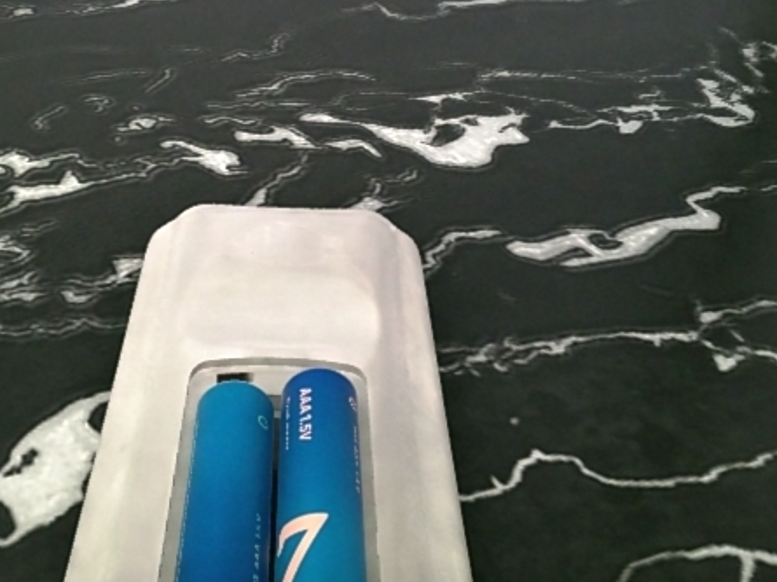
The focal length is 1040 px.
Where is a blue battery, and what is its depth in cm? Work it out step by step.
Position in the image: (238, 444)
Edges: (181, 524), (270, 530)
Apparent span = sqrt((270 - 181)^2 + (530 - 524)^2) = 89 px
Real span ≈ 1.0 cm
Distance = focal length * real span / apparent span = 1040 * 1.0 / 89 = 11.7 cm
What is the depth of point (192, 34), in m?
0.31
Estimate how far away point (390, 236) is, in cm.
18.6
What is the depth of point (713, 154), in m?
0.26
